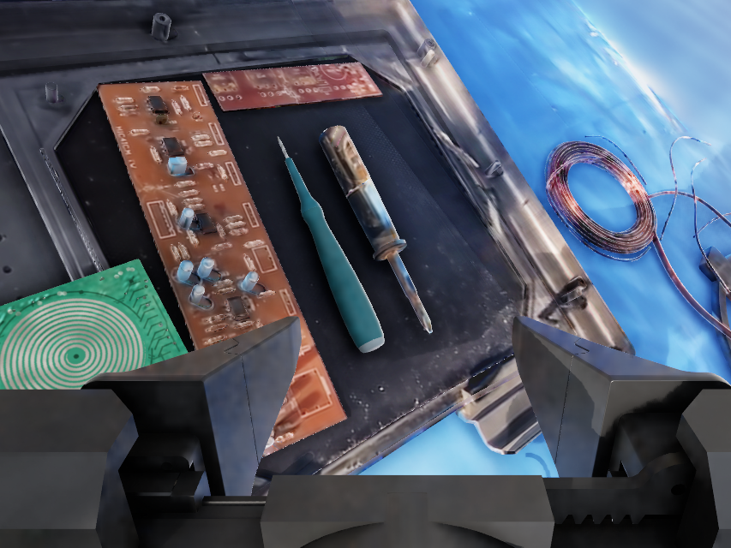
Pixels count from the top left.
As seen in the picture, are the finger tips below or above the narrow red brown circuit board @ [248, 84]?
Below
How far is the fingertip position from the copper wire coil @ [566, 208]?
257 millimeters
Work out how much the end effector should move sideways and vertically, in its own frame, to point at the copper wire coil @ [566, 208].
Right by 118 millimeters / down by 39 millimeters
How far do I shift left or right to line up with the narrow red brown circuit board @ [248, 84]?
Left by 90 millimeters
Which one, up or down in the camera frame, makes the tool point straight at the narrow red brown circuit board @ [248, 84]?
Up
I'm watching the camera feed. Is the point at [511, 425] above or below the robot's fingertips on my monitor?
Below
